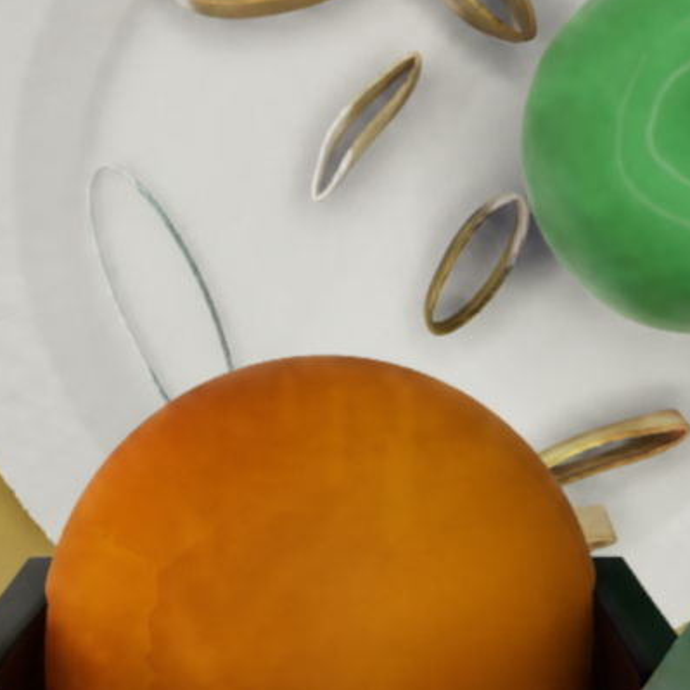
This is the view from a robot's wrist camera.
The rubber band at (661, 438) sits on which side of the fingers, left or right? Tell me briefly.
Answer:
Right, as far as I can tell.
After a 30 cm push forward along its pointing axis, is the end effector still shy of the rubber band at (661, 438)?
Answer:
No.
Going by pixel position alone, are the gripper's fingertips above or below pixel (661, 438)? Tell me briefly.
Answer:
The gripper's fingertips appear below pixel (661, 438) in the camera image.
